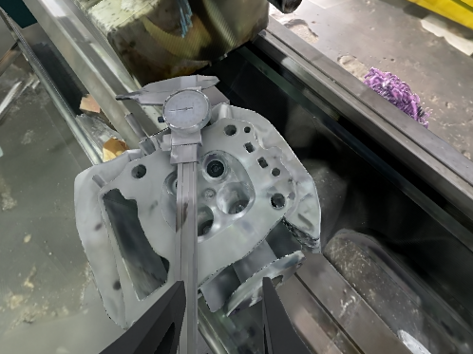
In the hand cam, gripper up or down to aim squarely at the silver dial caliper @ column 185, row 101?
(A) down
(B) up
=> (B) up
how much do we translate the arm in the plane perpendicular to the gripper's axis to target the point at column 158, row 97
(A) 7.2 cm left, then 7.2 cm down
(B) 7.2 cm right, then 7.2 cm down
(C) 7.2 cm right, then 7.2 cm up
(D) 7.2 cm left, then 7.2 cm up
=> (D) 7.2 cm left, then 7.2 cm up
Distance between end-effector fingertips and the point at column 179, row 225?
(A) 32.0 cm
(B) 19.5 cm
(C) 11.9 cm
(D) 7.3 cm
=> (D) 7.3 cm
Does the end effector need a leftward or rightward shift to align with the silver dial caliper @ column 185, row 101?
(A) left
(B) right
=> (A) left
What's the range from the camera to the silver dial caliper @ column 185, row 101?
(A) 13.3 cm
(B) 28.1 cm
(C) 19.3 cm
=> (C) 19.3 cm
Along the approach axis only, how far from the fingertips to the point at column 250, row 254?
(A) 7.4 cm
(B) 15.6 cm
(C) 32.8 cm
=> (A) 7.4 cm
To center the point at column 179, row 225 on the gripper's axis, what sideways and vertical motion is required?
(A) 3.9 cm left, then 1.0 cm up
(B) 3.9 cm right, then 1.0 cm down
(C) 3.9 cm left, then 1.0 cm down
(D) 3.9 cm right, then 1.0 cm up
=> (C) 3.9 cm left, then 1.0 cm down
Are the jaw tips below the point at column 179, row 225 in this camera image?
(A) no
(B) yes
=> (B) yes
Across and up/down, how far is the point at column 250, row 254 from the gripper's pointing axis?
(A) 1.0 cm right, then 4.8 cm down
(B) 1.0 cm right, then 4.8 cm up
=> (A) 1.0 cm right, then 4.8 cm down
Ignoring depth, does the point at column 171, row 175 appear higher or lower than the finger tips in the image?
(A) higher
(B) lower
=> (A) higher
